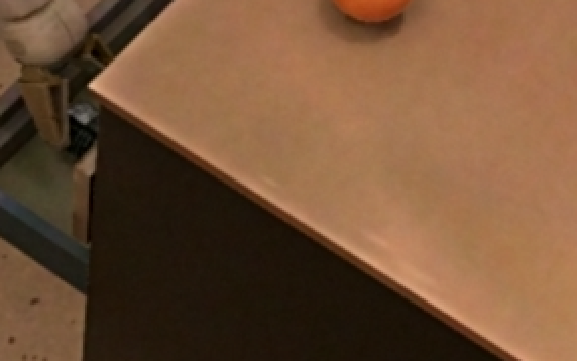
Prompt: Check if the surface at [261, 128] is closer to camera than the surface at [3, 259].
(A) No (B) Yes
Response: B

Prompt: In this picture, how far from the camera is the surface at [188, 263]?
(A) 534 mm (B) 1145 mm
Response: B

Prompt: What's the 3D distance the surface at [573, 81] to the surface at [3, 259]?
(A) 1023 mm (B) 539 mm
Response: A

